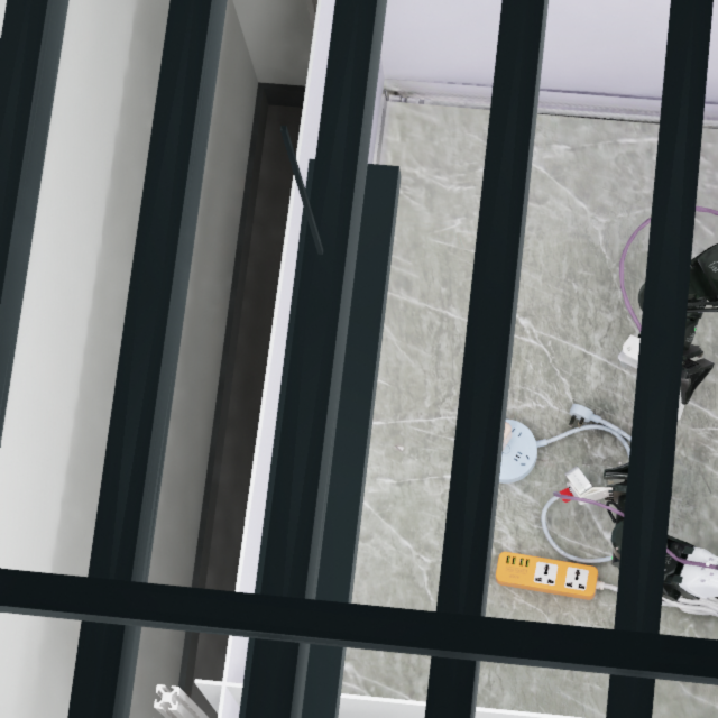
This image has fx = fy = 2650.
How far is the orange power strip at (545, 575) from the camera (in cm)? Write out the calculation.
Actual size ≈ 17.1 cm
Edge pixels: (497, 567), (603, 585)
Size in the image = √((603 − 497)² + (585 − 567)²) = 108 px
Depth = focal length × actual size ÷ size in the image = 2650 × 17.1 ÷ 108 = 419.6 cm
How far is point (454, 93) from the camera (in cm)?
451.1
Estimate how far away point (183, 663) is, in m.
4.934
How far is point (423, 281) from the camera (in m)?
4.395
